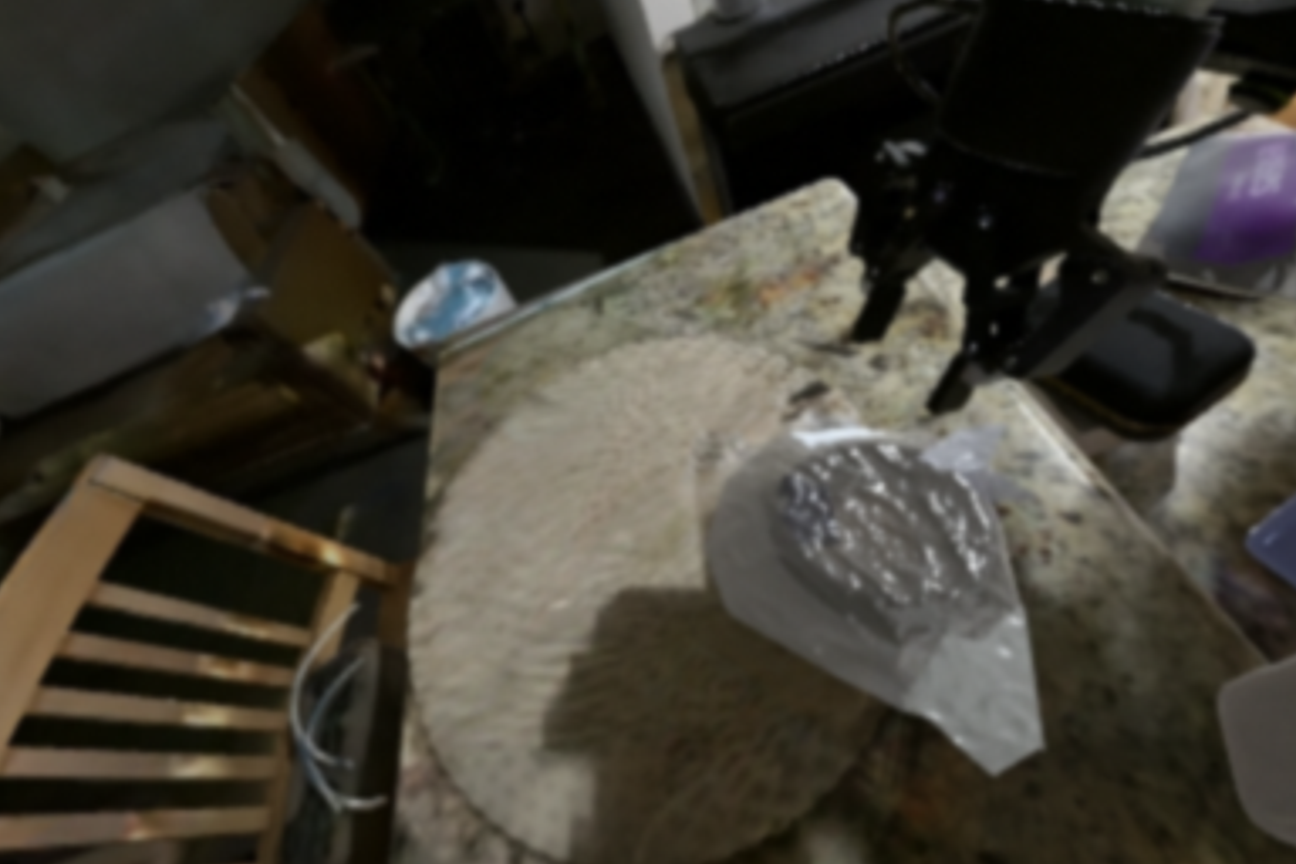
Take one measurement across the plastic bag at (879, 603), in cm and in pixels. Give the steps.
Actual span ≈ 15.9 cm
Endpoints: (726, 609), (1018, 598)
Span in the image = √((1018 - 726)² + (609 - 598)²) = 292 px
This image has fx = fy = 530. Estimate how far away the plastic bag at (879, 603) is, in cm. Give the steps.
Distance = focal length × actual span / span in the image = 530 × 15.9 / 292 = 28.9 cm
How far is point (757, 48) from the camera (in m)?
1.301
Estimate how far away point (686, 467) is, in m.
0.415
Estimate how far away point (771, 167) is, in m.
1.760
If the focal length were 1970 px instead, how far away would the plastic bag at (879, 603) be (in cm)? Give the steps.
Distance = focal length × actual span / span in the image = 1970 × 15.9 / 292 = 107.3 cm
